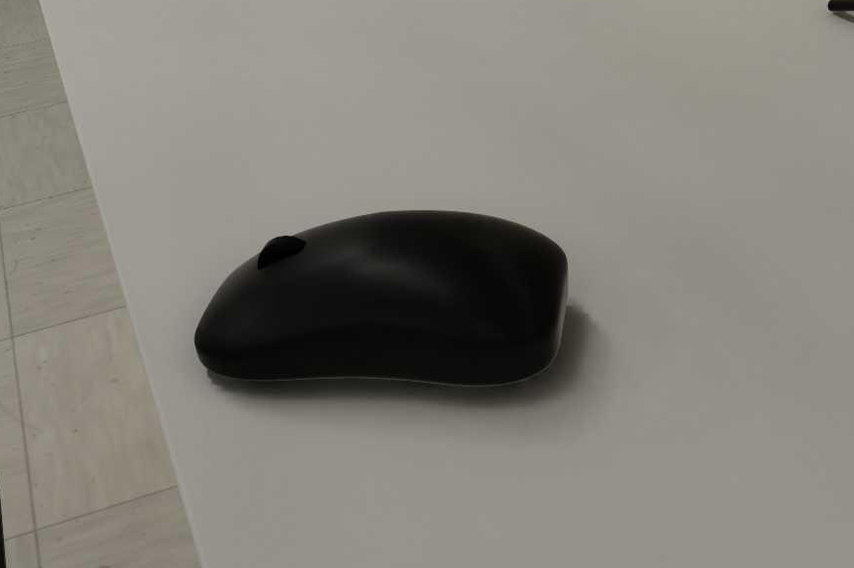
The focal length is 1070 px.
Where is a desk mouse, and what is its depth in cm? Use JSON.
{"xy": [423, 291], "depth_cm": 28.8}
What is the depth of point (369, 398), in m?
0.31
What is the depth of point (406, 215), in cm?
31.0
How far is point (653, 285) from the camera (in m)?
0.34
